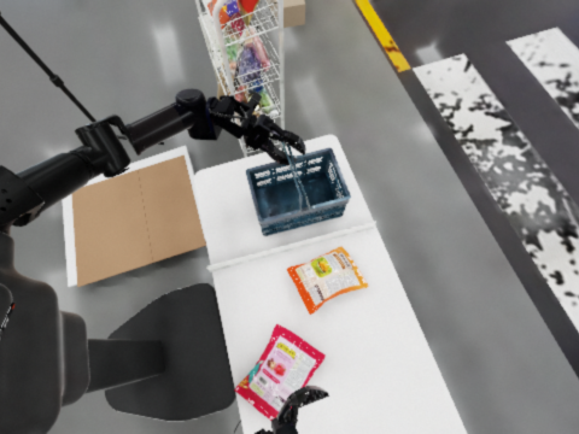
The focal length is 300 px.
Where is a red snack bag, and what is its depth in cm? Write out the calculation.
Location: (265, 386)
Edge pixels: (254, 407), (302, 339)
Size in the image = sqrt((302 - 254)^2 + (407 - 339)^2) = 83 px
Physical size ≈ 23.6 cm
Depth = focal length * physical size / size in the image = 300 * 23.6 / 83 = 85.3 cm
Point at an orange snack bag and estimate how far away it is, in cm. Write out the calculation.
Location: (331, 277)
Edge pixels: (298, 291), (355, 264)
Size in the image = sqrt((355 - 298)^2 + (291 - 264)^2) = 63 px
Physical size ≈ 21.5 cm
Depth = focal length * physical size / size in the image = 300 * 21.5 / 63 = 102.4 cm
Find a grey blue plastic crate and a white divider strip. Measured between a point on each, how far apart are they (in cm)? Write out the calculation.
Grey blue plastic crate: pixel (286, 201), depth ≈ 112.6 cm
White divider strip: pixel (285, 247), depth ≈ 103.8 cm
Gap in the image plane ≈ 16.3 cm
Depth gap = 112.6 - 103.8 = 8.8 cm
Straight-line distance = sqrt(gap in the image plane^2 + depth gap^2) = sqrt(16.3^2 + 8.8^2) = 18.5 cm
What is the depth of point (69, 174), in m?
0.636
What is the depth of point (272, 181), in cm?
112.3
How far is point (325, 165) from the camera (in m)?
1.109
